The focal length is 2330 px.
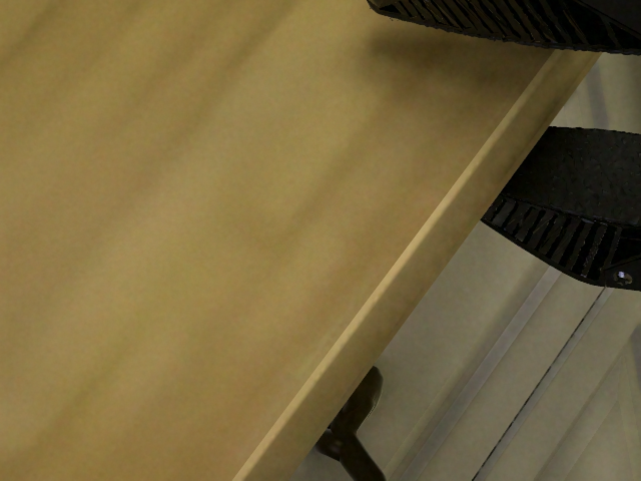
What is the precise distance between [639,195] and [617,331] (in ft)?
1.02

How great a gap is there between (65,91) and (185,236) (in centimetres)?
5.8

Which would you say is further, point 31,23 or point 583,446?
point 583,446

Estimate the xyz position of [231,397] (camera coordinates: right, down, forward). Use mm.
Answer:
(-18, 32, 474)

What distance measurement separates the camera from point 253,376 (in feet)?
1.56

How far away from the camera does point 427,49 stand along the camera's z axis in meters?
0.53

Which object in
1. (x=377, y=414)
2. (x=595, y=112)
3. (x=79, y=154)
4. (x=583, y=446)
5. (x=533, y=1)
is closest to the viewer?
(x=533, y=1)

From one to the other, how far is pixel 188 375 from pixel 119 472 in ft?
0.09

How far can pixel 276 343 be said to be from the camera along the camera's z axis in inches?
18.91

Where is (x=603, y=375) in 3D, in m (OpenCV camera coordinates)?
(0.103, 0.049, 0.847)

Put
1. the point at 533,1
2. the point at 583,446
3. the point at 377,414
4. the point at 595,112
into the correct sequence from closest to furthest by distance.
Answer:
1. the point at 533,1
2. the point at 377,414
3. the point at 595,112
4. the point at 583,446

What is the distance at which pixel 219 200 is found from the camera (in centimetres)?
50.9

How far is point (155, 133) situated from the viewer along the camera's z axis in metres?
0.53

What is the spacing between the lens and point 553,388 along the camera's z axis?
2.666 ft

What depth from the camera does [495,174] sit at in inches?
20.07

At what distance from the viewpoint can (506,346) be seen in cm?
77.0

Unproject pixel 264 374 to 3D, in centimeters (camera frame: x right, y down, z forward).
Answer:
(-1.1, 2.7, 47.6)

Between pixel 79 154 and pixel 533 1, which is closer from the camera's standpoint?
pixel 533 1

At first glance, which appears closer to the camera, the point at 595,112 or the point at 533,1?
the point at 533,1

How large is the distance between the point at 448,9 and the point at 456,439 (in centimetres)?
28.2

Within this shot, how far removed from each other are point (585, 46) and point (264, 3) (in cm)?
8.9

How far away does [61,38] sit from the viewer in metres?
0.55
